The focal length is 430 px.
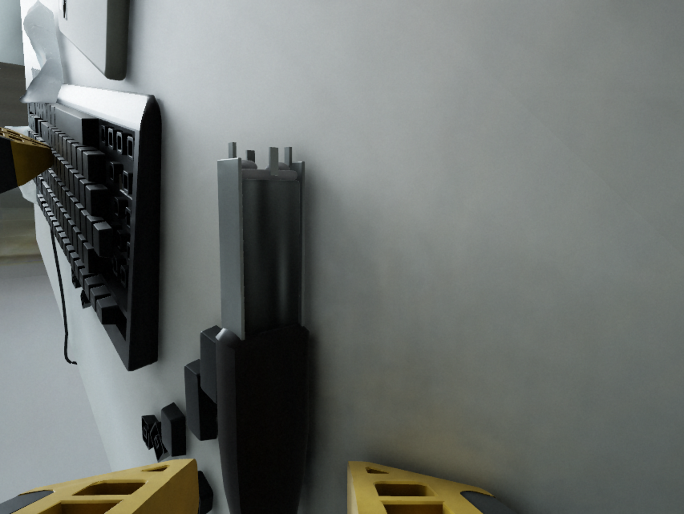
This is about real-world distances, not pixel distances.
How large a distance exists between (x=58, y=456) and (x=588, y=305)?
151.9 cm

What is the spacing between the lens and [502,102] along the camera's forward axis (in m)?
0.07

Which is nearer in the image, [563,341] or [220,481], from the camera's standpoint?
[563,341]

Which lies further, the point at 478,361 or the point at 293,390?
the point at 293,390

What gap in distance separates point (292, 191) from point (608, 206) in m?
0.07

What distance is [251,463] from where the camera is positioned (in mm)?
113

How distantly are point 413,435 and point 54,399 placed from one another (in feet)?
5.45

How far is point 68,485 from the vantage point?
0.266 feet

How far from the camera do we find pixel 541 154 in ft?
0.23

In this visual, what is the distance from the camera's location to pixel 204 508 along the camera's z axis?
19.0 centimetres

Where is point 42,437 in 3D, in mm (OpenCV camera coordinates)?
(-902, 541, 1230)

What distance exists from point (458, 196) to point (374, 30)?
0.04 metres

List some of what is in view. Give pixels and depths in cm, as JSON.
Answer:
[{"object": "dark handled utensil", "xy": [276, 385], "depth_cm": 11.4}, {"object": "black keyboard", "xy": [94, 128], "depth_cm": 25.7}, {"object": "white crumpled tissue", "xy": [45, 32], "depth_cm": 37.5}, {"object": "removed black keycap", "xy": [172, 425], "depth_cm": 20.8}]

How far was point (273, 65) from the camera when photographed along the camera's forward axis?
0.413 ft

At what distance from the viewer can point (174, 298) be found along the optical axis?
21.0cm

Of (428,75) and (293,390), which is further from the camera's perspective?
(293,390)

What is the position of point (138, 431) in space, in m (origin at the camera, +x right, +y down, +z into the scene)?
(-0.143, 0.123, 0.291)

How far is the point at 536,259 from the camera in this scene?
2.88 inches
